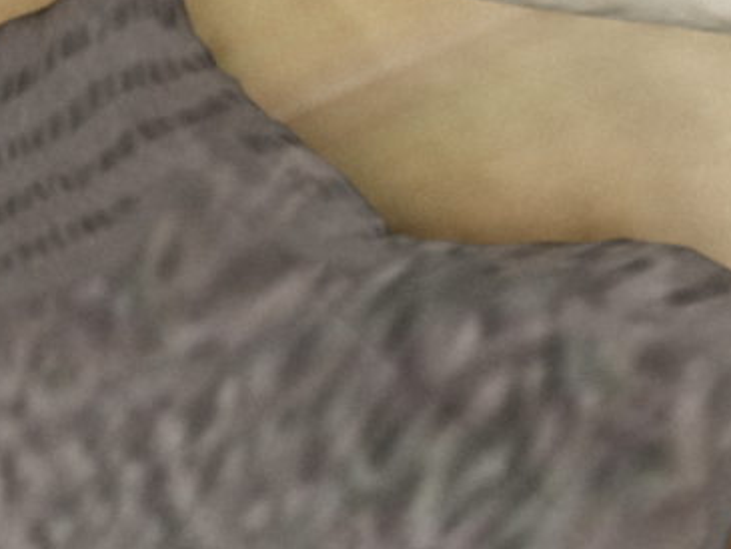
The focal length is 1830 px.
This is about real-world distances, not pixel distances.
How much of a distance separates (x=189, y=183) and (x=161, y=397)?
2.0cm

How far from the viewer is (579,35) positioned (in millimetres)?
200

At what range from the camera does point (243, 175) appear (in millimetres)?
172

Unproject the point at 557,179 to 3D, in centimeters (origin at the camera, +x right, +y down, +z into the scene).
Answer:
(2.1, -1.0, 20.1)

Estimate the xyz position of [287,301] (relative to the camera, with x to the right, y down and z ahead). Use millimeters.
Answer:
(-7, 3, 173)

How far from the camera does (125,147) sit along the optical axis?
0.174 metres

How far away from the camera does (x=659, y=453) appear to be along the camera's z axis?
0.171 meters

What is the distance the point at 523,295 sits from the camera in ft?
0.572

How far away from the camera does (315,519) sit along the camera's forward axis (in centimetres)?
17.1

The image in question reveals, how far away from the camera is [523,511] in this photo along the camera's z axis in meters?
0.170

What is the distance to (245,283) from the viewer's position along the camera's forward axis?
0.172m

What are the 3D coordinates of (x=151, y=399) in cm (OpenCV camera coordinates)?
(-2.0, 1.2, 17.3)

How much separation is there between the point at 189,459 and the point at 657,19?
7.1 cm

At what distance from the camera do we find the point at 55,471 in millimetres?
174

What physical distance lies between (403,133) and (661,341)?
0.137 ft
